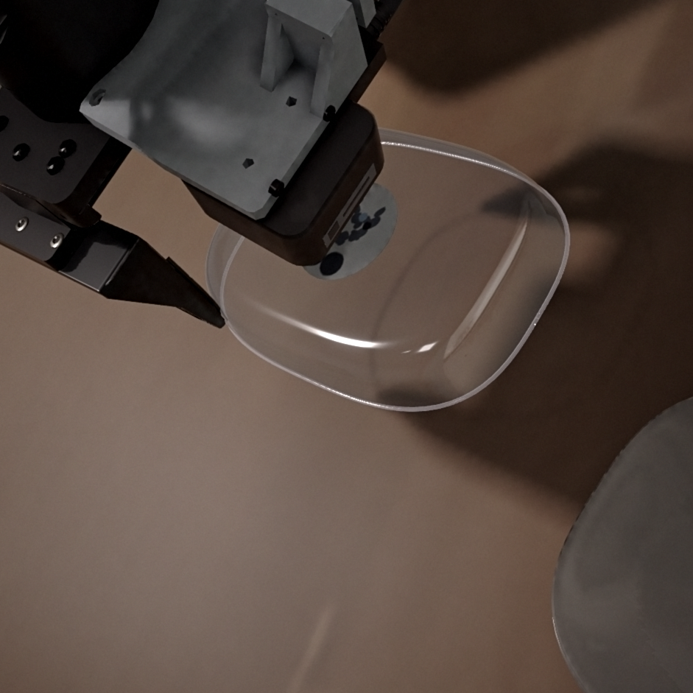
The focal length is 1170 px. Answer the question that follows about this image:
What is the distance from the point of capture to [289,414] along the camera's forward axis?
45.7 centimetres

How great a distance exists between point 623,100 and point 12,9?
234 millimetres

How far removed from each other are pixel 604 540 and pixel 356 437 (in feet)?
0.541

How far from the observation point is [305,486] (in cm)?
43.8

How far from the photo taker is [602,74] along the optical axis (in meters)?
0.450

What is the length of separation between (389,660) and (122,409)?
0.179 m

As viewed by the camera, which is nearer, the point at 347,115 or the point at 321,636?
the point at 347,115

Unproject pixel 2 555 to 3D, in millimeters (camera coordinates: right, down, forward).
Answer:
(-148, 90, 506)

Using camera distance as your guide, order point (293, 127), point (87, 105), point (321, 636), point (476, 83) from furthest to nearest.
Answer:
point (476, 83)
point (321, 636)
point (87, 105)
point (293, 127)

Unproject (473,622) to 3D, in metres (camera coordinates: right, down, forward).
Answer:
(0.041, 0.090, 0.380)

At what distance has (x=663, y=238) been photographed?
40.5 centimetres

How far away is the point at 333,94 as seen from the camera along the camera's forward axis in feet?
0.973

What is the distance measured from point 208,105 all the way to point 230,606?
0.668 ft

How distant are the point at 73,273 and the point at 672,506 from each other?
0.184 meters

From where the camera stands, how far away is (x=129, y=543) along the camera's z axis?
471 millimetres

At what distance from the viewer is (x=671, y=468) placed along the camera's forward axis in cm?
28.3

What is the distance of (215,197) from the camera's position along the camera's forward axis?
11.85 inches

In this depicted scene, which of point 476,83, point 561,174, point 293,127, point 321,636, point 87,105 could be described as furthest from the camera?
point 476,83

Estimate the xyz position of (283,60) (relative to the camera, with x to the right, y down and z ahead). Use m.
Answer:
(-0.016, -0.073, 0.299)

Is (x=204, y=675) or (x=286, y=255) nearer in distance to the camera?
(x=286, y=255)

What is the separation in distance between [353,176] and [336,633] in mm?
174

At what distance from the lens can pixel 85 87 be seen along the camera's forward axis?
0.329m

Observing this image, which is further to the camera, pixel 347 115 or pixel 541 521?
pixel 541 521
